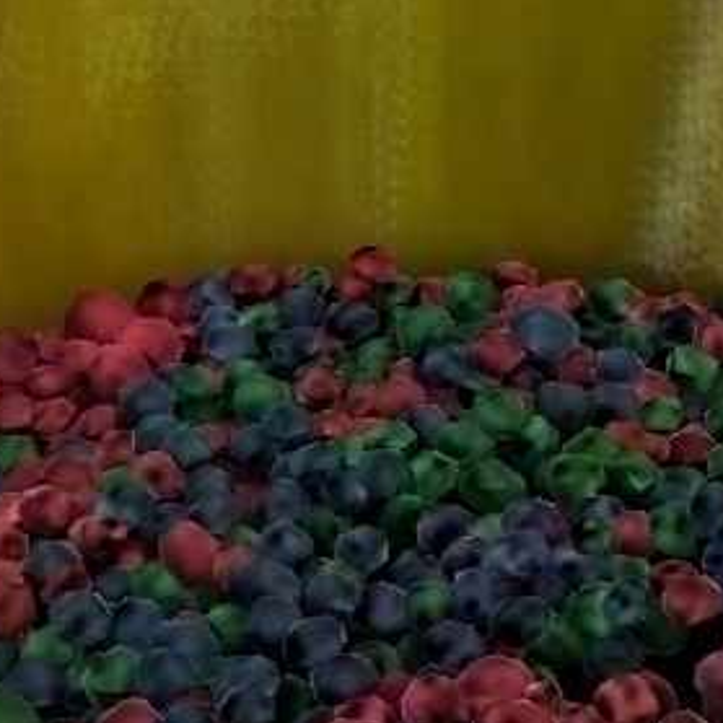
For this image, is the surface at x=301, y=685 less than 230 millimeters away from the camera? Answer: yep
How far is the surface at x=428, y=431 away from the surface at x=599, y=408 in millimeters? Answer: 16 millimeters
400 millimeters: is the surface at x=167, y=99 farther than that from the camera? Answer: nope
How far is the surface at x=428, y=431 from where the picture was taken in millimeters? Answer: 149 millimeters
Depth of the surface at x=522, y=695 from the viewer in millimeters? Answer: 124 millimeters
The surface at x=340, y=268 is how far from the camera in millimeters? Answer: 171 millimeters
